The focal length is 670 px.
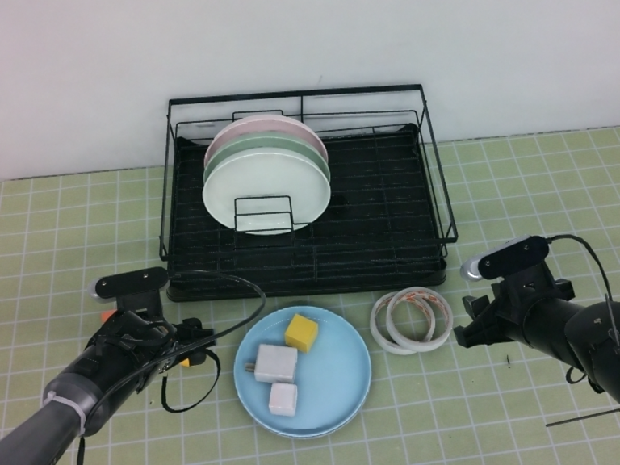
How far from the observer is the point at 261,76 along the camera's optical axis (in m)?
1.02

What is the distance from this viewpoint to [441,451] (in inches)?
33.99

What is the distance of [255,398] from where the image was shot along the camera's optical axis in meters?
0.89

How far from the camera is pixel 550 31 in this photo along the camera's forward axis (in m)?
1.00

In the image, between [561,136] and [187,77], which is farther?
[561,136]

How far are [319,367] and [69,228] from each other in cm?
46.1

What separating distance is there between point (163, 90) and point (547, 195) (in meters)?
0.63

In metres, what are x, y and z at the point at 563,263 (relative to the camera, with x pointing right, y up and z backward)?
(0.384, -0.047, -1.013)

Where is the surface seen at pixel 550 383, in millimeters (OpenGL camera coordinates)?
(327, -206, -911)

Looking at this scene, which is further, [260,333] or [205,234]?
[205,234]

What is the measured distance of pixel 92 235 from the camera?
41.39 inches

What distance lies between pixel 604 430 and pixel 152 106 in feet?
2.63

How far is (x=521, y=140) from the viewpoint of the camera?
3.764 ft

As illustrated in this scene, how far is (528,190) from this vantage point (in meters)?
1.09

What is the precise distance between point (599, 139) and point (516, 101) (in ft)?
0.54

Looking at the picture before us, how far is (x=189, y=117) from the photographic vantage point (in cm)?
108.3

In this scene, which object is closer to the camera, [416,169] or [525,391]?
[525,391]
